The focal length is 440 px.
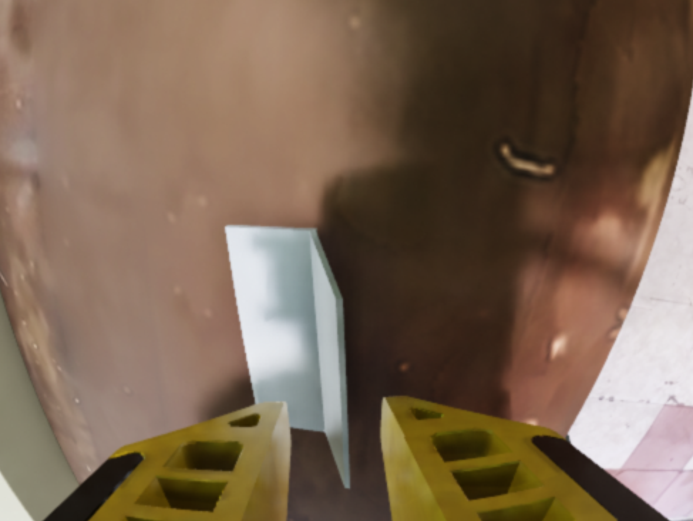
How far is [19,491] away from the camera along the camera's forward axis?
0.452ft

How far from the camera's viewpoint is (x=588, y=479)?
49 millimetres

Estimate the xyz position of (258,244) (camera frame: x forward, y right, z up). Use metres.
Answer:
(0.102, -0.021, 0.004)

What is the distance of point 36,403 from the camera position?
0.153 m

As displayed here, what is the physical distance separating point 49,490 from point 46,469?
13 mm

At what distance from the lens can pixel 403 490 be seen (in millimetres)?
69

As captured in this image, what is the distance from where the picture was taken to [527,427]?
0.221 feet

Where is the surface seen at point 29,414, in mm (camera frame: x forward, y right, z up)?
(148, -138, -69)

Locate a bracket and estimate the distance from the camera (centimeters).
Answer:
[271, 305], 10.8 centimeters

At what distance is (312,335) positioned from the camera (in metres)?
0.110

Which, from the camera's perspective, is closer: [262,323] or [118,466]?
[118,466]

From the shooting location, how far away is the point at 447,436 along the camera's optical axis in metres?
0.070

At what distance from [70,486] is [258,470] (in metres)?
0.196

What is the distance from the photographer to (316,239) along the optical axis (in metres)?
0.097

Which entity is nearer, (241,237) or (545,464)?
(545,464)

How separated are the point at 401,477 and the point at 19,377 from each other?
16.4 centimetres

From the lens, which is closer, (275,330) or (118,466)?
(118,466)
